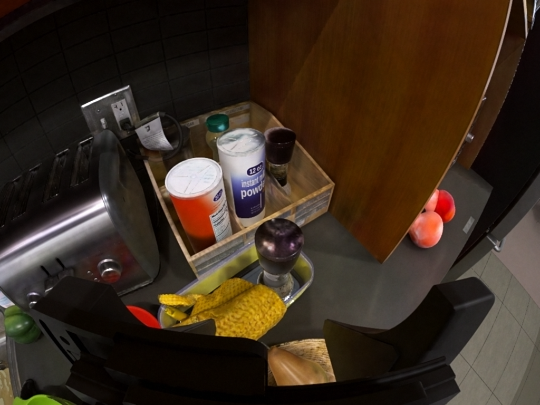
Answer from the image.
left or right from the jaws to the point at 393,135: right
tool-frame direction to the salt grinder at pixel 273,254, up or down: down
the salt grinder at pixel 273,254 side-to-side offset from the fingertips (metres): right 0.005
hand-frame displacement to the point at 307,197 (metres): right 0.067, down 0.015, forward 0.288
